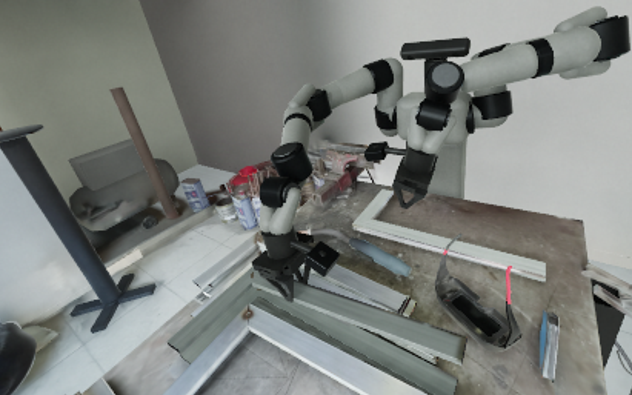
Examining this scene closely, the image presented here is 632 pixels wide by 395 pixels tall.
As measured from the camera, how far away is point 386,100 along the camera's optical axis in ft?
2.757

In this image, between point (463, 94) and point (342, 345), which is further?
point (463, 94)

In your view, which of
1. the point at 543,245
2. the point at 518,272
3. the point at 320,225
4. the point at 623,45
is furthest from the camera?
the point at 320,225

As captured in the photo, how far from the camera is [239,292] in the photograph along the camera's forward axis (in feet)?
2.055

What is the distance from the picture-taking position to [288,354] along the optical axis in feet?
1.876

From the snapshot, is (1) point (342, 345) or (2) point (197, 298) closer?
(1) point (342, 345)

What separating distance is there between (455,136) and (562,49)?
0.334 metres

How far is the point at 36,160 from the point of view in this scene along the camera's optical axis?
1.642m

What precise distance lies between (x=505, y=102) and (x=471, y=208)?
30.0cm

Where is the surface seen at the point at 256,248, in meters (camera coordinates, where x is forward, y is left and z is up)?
(0.808, 0.143, -0.122)

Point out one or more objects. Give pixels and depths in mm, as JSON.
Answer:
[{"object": "black cross base stand", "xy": [22, 162], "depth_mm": 1601}, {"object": "grey clamp", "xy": [625, 303], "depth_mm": 540}, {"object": "black welding goggles", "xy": [466, 308], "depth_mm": 551}]

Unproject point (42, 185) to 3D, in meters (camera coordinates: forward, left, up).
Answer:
(1.682, 1.388, 0.089)

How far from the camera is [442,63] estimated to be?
0.469 m

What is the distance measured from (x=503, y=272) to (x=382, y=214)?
0.338 meters

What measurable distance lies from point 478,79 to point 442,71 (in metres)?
0.064

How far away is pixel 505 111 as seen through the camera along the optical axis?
673 mm

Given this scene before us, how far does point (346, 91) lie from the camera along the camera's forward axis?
0.762 meters

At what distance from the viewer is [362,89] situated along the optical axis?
77.6 centimetres
